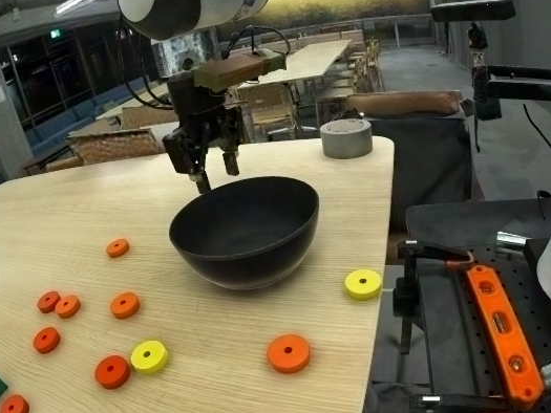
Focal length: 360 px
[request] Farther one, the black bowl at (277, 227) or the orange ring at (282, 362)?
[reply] the black bowl
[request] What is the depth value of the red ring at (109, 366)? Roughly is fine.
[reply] roughly 12 inches
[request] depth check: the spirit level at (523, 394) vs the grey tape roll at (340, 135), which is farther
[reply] the grey tape roll
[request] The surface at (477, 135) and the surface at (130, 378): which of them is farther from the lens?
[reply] the surface at (477, 135)
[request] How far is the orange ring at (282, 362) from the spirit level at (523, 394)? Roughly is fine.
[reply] roughly 9 inches
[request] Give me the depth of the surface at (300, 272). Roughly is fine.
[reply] roughly 15 inches
